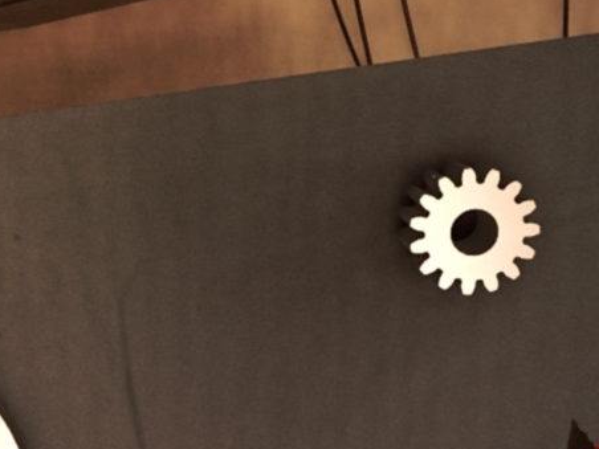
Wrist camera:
1. How far apart are the silver planetary gear at pixel 490,203 and the spot at pixel 437,53 in real space, point to point? (in cm) Tell me briefly.
I get 94.1 cm.
2. What's the range from the camera to the silver planetary gear at pixel 490,203? (in cm) Tell me briefly.
I'd say 27.2 cm.
3. Need to know how much deeper the spot at pixel 183,12 is than the spot at pixel 381,339. (in cm) Tell me briefly.
The gap is 84.4 cm.
4. Compute the depth of the spot at pixel 143,407 in camera coordinates. (in cm) Tell me briefly.
Depth: 30.5 cm.
5. Tell me if the spot at pixel 273,293 is beyond 18 cm from the camera.
yes
6. Measure the straight-line distance from the spot at pixel 122,334 to the spot at pixel 273,293. (in cm) Tell me briefly.
I get 5.9 cm.
7. Quick one: depth of the spot at pixel 122,334? (in cm) Tell me briefly.
Approximately 30.0 cm.
